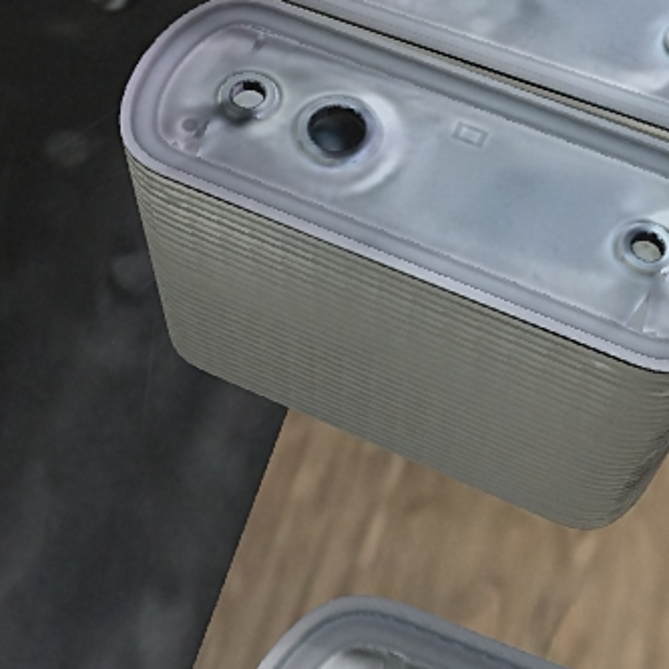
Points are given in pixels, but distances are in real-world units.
The segment joining the spot at pixel [595, 135] and the spot at pixel [302, 85] has a length of 0.046 m.
The range from the camera to the spot at pixel [635, 49] is 0.190 m.
Seen from the camera, the spot at pixel [627, 177] lies at a depth of 0.179 m.
The camera is separated from the spot at pixel [438, 390] by 0.198 m.
Measured from the camera, the spot at pixel [547, 473] is 0.206 m away.
The estimated distance from the spot at pixel [308, 59] to the spot at pixel [438, 390] is 0.057 m.
